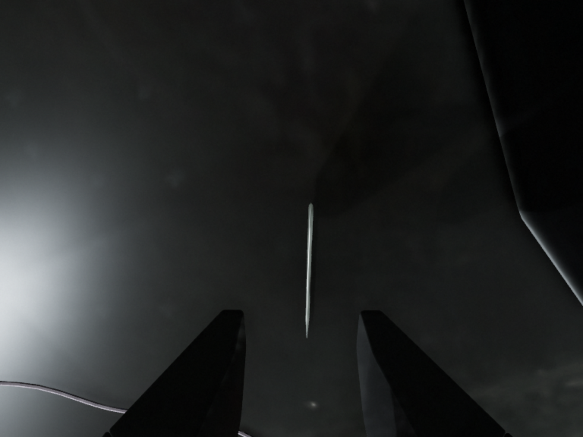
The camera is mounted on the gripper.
Q1. Which has the larger depth value, the loose thread seen at (54,391) or the spot at (538,32)? Reply in plain English.
A1. Looking at the loose thread seen at (54,391) and the spot at (538,32), the one further back is the loose thread seen at (54,391).

Q2. Quick sanity check: the silver sewing needle seen at (310,218) more than 2.9 inches out from the camera?
A2. yes

Q3. Tell me the distance between the camera and the spot at (392,386). Reply in plain English.
A3. Seen from the camera, the spot at (392,386) lies at a depth of 2.8 inches.

